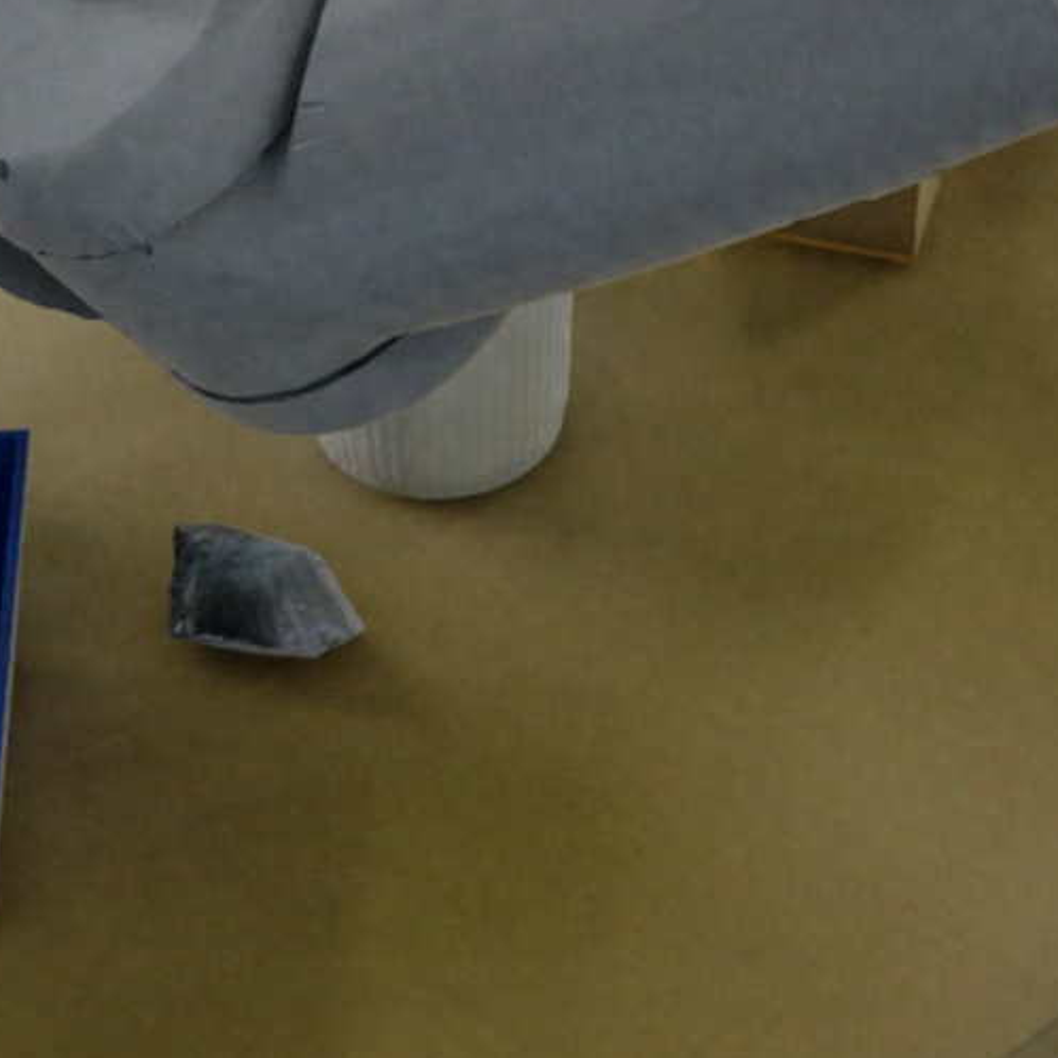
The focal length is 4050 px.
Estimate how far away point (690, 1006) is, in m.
1.141
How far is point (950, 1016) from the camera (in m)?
1.137
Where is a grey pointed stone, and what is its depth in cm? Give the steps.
Pixel: (306, 620)
Edge pixels: (254, 653), (276, 540)
Size in pixels = √((276 − 254)² + (653 − 540)²) = 115 px
Actual size ≈ 3.6 cm
Distance from the camera = focal length × actual size ÷ size in pixels = 4050 × 3.6 ÷ 115 = 126.8 cm
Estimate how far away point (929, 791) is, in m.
1.196
